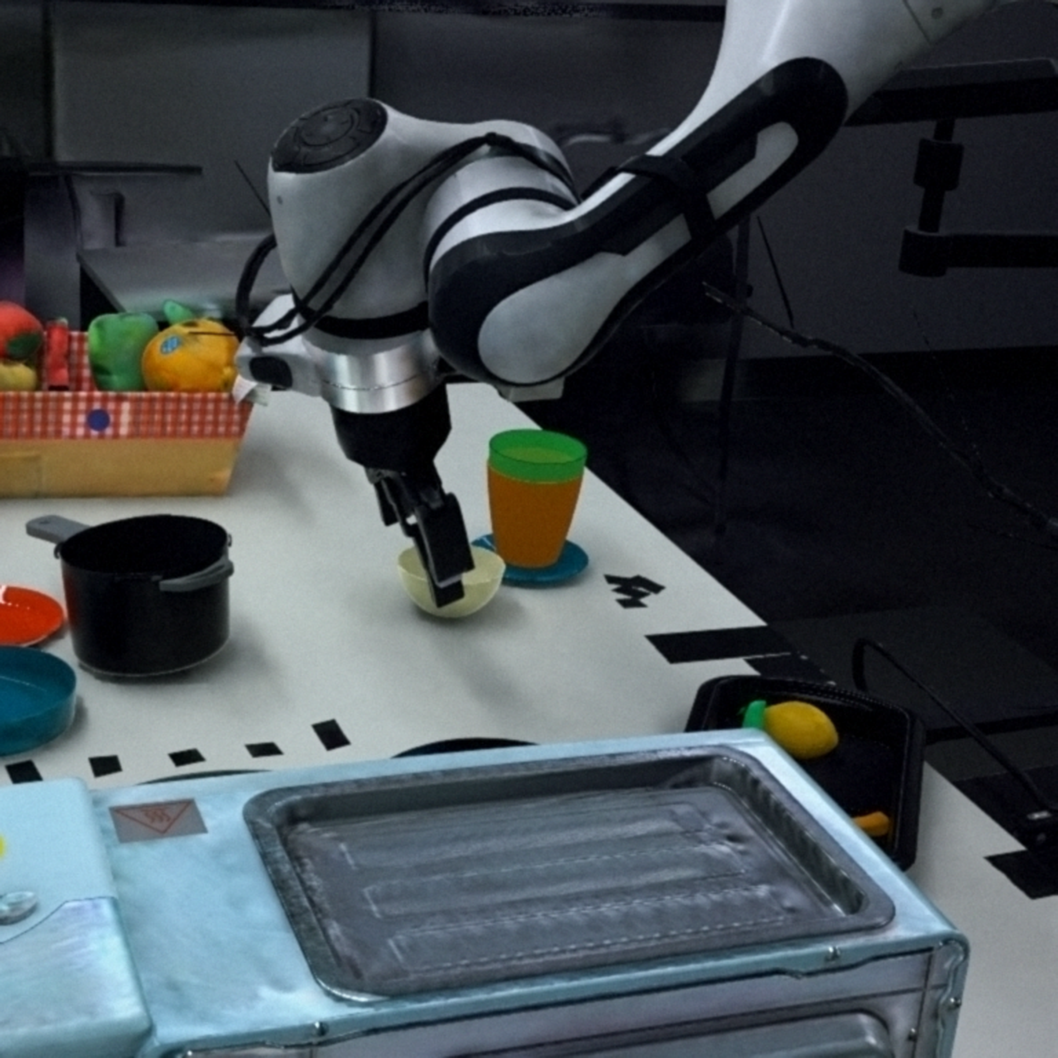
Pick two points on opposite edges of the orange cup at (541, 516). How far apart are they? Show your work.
True span ≈ 6.5 cm
Opposite edges: (490, 510), (571, 521)
Apparent span = sqrt((571 - 490)^2 + (521 - 510)^2) = 82 px
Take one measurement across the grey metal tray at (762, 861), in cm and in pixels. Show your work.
True span ≈ 22.9 cm
Opposite edges: (279, 900), (831, 837)
Apparent span = sqrt((831 - 279)^2 + (900 - 837)^2) = 556 px
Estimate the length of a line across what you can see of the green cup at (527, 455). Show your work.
True span ≈ 7.9 cm
Opposite edges: (489, 455), (586, 455)
Apparent span = 586 - 489 = 97 px
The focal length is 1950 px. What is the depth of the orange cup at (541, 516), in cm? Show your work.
Distance from the camera = focal length * true span / apparent span = 1950 * 6.5 / 82 = 154.6 cm
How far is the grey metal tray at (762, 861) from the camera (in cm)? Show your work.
Distance from the camera = focal length * true span / apparent span = 1950 * 22.9 / 556 = 80.3 cm
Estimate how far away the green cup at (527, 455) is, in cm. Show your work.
Distance from the camera = focal length * true span / apparent span = 1950 * 7.9 / 97 = 158.8 cm
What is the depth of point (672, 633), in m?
1.48
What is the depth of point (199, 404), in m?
1.60
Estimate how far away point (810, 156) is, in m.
1.05
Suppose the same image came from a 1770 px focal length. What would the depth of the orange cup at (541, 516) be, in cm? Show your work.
Distance from the camera = focal length * true span / apparent span = 1770 * 6.5 / 82 = 140.3 cm
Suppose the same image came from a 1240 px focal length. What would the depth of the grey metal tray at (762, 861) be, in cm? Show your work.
Distance from the camera = focal length * true span / apparent span = 1240 * 22.9 / 556 = 51.1 cm
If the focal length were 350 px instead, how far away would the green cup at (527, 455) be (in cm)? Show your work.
Distance from the camera = focal length * true span / apparent span = 350 * 7.9 / 97 = 28.5 cm
